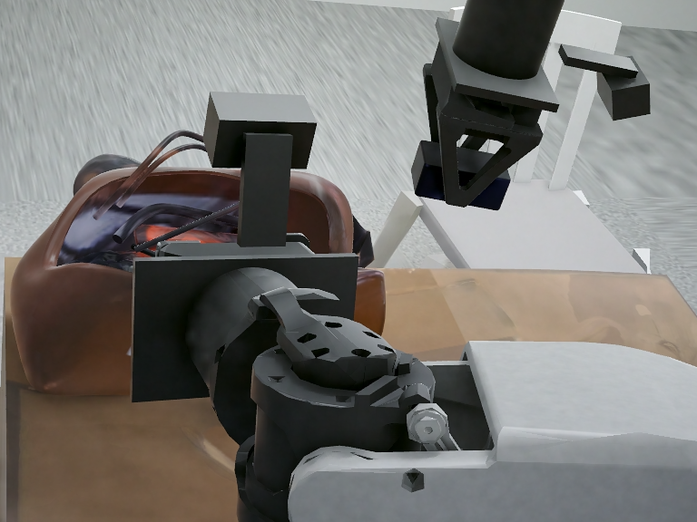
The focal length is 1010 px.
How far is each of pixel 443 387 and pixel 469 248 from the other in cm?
173.8

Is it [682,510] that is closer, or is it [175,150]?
[682,510]

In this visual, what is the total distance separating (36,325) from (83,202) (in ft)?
0.293

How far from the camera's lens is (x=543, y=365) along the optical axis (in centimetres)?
35.3

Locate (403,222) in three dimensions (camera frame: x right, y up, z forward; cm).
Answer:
(12.3, 8.6, 224.6)

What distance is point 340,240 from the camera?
0.700m

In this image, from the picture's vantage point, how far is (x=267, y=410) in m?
0.322

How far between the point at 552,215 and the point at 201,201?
1713mm

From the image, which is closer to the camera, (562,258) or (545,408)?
(545,408)

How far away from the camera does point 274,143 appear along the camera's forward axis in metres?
0.418

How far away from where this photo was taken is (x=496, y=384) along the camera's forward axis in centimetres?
33.5

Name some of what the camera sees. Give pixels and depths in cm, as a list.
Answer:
- black charger brick (431, 158): 67.4 cm

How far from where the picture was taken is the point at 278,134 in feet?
1.378

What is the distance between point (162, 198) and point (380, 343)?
39.4cm

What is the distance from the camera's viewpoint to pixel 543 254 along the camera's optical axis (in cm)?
217.1

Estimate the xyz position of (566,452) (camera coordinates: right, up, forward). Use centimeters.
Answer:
(6.5, -5.7, 29.8)

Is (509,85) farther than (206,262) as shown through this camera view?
Yes

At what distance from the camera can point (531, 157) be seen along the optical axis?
2.368 meters
